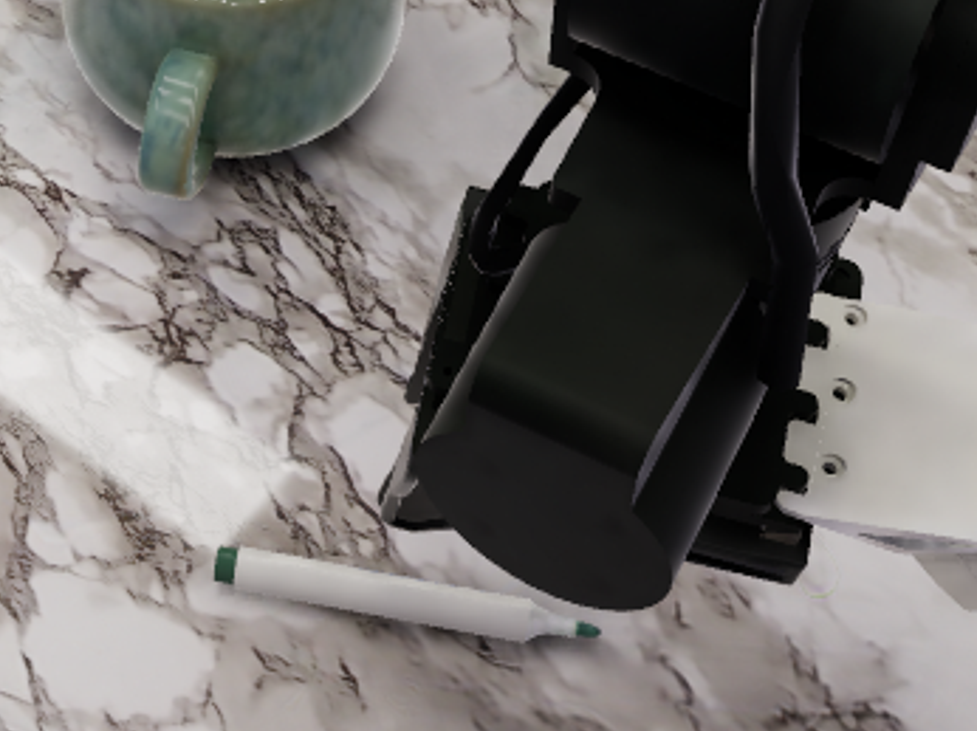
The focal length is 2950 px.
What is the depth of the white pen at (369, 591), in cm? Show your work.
True size ~ 11.3 cm
Endpoints: (214, 563), (600, 634)
Size in the image = sqrt((600 - 214)**2 + (634 - 563)**2) = 392 px
Depth = focal length * true size / size in the image = 2950 * 11.3 / 392 = 85.0 cm
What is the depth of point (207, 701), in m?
0.843
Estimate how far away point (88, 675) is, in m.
0.848
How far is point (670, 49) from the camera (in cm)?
58.4
